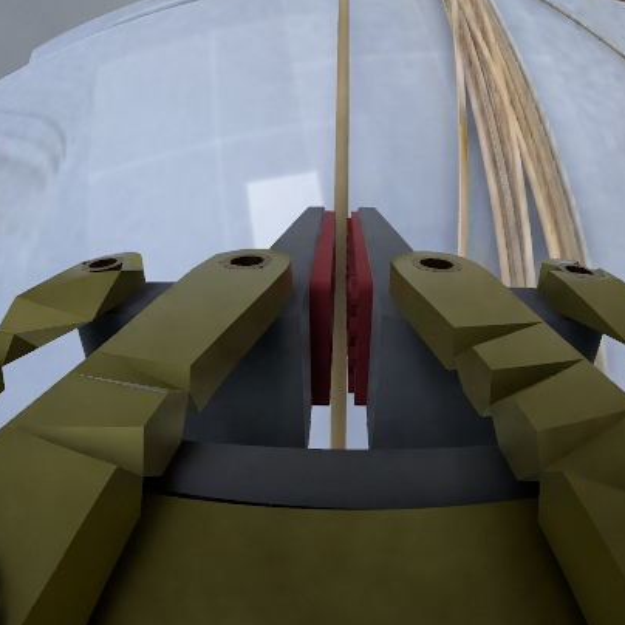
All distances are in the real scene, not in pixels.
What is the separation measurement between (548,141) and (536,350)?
0.642 ft

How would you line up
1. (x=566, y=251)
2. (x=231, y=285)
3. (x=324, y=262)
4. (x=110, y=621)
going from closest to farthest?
(x=110, y=621) → (x=231, y=285) → (x=324, y=262) → (x=566, y=251)

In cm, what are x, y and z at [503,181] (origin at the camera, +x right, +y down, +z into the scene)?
(8.7, -6.0, 16.5)

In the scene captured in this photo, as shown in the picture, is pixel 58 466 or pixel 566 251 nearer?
pixel 58 466

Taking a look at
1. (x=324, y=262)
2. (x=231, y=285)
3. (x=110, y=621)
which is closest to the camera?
(x=110, y=621)

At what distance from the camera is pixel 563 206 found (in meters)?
0.16

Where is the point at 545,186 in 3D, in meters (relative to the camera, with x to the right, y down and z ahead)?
(0.112, -0.061, 0.167)

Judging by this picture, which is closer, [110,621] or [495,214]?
[110,621]

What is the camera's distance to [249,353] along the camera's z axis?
0.04 meters

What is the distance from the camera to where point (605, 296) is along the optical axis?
0.04m

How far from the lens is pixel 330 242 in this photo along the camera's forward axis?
2.98 inches

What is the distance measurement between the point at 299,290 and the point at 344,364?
62 millimetres

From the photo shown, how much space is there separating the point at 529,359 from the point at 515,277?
15.5cm

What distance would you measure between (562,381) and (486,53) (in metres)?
0.22

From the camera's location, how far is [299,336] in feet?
0.15

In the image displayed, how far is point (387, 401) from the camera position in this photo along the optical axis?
0.05 meters

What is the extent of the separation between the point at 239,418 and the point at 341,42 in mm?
141

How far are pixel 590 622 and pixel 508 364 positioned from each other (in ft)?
0.06

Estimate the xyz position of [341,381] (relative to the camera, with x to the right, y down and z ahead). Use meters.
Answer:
(0.008, 0.019, 0.108)

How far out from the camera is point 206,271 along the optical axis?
0.143ft

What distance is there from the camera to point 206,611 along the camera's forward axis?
15 millimetres

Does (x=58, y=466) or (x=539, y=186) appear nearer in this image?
(x=58, y=466)

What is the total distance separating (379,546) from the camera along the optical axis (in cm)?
1.8
